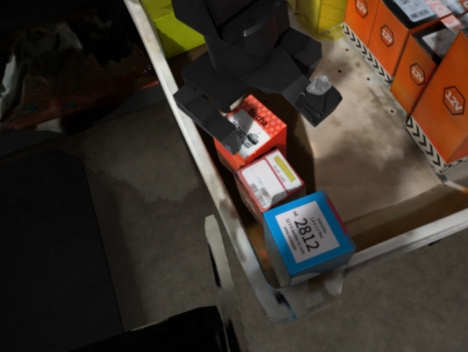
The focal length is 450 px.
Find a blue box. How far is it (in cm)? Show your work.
Pixel: (291, 232)
Endpoints: (291, 201), (321, 274)
Span in pixels = sqrt((321 - 291)**2 + (274 - 201)**2) = 79 px
True span ~ 7.2 cm
Distance = focal length * true span / span in pixels = 450 * 7.2 / 79 = 41.0 cm
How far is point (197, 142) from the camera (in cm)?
51.0
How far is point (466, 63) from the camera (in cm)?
43.0
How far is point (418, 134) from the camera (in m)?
0.56
